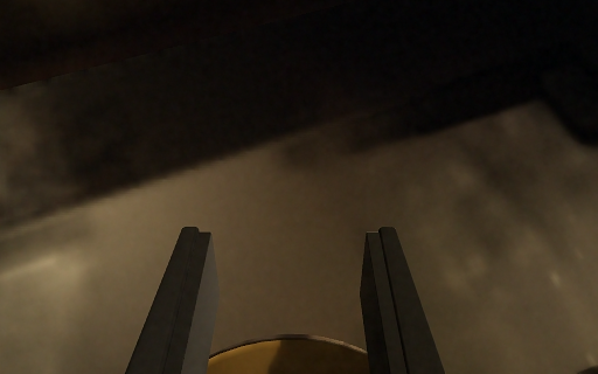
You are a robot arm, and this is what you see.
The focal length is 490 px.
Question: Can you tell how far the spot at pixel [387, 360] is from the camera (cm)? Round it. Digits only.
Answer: 9

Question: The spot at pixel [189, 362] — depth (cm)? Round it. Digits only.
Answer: 10

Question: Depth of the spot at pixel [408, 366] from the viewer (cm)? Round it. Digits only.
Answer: 9

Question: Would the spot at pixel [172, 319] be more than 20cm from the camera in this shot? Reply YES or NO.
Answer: NO

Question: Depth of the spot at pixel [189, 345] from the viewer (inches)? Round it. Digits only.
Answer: 4

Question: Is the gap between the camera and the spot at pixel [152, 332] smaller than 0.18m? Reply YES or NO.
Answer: YES

